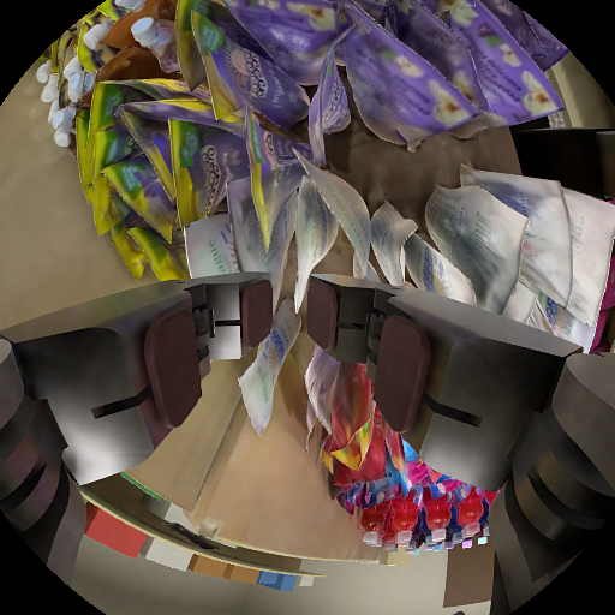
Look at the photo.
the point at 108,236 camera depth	7.6in.
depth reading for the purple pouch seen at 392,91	4.7in.
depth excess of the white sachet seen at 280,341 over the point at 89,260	6.6in.
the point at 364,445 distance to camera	10.4in.
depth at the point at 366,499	15.1in.
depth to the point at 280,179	7.3in.
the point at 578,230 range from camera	4.4in.
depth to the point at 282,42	4.7in.
